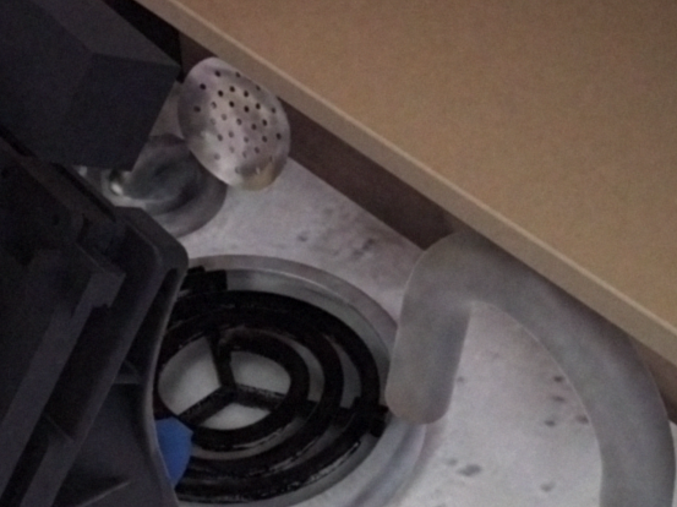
### How far is the silver perforated utensil near (206,145) away from the spot at pixel (26,503) in inches? Digits only.
11.8

### How far is the silver perforated utensil near (206,145) from where the picture was taken in inches? Digits only.
33.5

### Tell me the distance from the viewpoint to the spot at pixel (41,257). (Unit: inches) Digits only.
21.3

### Between the spot at pixel (26,503) and the spot at pixel (495,354), which is at greater depth?
spot at pixel (495,354)

### What's the as-the-crow-flies distance from the spot at pixel (86,314) to the spot at pixel (495,354) in inches? Digits only.
13.3

